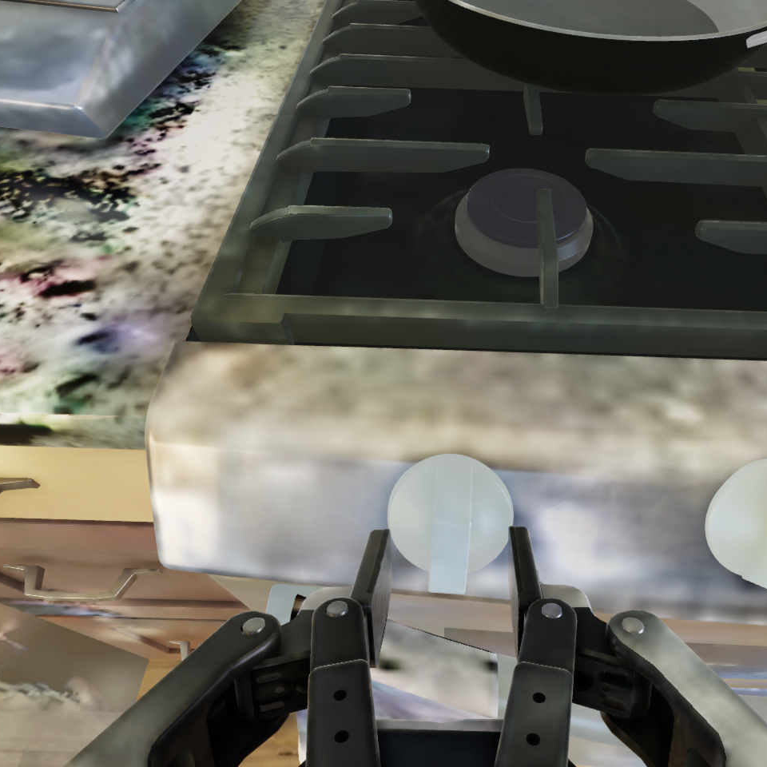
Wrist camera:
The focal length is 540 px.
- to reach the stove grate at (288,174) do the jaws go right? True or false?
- False
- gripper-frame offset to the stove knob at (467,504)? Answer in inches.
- 0.2 in to the right, then 0.4 in up, then 0.5 in forward
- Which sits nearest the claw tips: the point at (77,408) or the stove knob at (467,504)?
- The stove knob at (467,504)
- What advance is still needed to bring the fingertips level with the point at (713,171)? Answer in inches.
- 6.4 in
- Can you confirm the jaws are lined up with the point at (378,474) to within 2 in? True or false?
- True
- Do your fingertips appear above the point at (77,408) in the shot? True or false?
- False
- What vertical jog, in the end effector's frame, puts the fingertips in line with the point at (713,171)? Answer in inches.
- 5.3 in up
